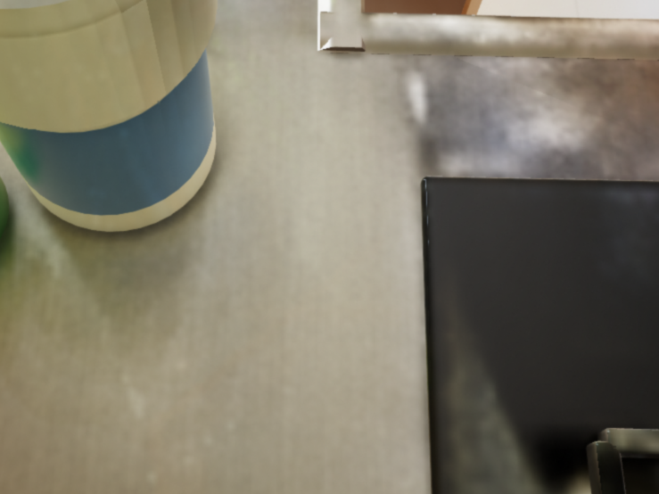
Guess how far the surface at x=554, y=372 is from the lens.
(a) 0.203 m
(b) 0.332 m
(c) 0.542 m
b
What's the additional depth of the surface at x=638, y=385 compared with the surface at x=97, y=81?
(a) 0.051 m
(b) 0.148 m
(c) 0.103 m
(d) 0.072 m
c
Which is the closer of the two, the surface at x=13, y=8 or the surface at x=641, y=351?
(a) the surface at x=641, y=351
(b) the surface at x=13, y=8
b
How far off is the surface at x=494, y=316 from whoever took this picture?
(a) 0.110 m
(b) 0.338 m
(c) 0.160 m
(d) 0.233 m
b
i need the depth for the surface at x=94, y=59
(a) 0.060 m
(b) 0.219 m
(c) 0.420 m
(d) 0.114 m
b
